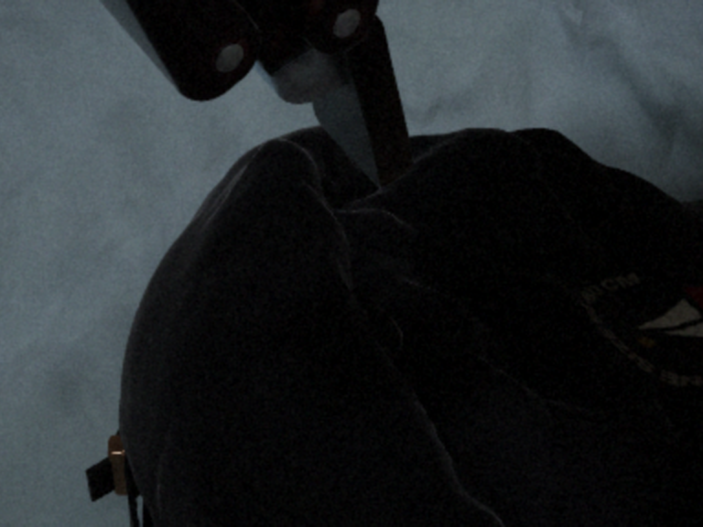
**Question:** How do pixel (205, 33) and pixel (573, 321) compare, which is closer to the camera?
**Answer:** pixel (205, 33)

**Question:** Compute the norm of the vector from pixel (509, 489) to pixel (205, 33). Measure in cm. A rough figure will do.
**Answer:** about 15 cm

**Question:** Straight-line distance, pixel (194, 253) to pixel (341, 130)? Measure in cm. A rough figure will do.
**Answer:** about 11 cm

**Question:** Which sits further from the lens, pixel (341, 130) or pixel (566, 328)?
**Answer:** pixel (566, 328)

**Question:** Measure the straight-line distance from pixel (573, 253) to pixel (573, 321). Measure in cm. A rough figure will do.
**Answer:** about 3 cm

